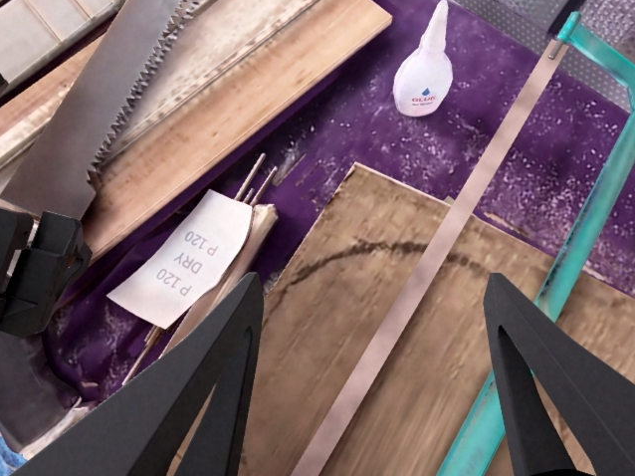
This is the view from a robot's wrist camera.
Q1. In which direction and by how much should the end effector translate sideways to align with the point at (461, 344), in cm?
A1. The left/right gap between the gripper fingers and the point at (461, 344) measures 5.5 centimetres to the right.

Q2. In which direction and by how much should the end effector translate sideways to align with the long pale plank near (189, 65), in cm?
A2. The left/right gap between the gripper fingers and the long pale plank near (189, 65) measures 15.0 centimetres to the left.

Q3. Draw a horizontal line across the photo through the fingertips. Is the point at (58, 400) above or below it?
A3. In the photo, the point at (58, 400) is below the fingertips.

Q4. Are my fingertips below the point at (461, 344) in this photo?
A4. No.

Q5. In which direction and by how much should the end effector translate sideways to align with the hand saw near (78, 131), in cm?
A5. The left/right gap between the gripper fingers and the hand saw near (78, 131) measures 22.4 centimetres to the left.

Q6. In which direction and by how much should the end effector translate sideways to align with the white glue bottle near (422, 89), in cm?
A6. The left/right gap between the gripper fingers and the white glue bottle near (422, 89) measures 4.2 centimetres to the right.

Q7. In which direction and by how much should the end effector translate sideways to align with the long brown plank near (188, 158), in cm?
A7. The left/right gap between the gripper fingers and the long brown plank near (188, 158) measures 14.4 centimetres to the left.

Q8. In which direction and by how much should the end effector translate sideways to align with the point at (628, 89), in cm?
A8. The left/right gap between the gripper fingers and the point at (628, 89) measures 17.7 centimetres to the right.

